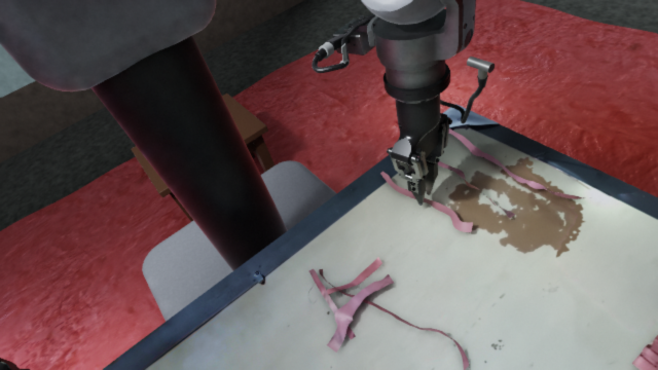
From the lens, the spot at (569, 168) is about 547mm away.
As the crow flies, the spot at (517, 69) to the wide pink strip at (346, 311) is 1427mm.
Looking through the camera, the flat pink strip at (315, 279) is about 508mm away.
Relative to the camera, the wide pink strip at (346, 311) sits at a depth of 462mm.
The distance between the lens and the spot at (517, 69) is 1531mm.
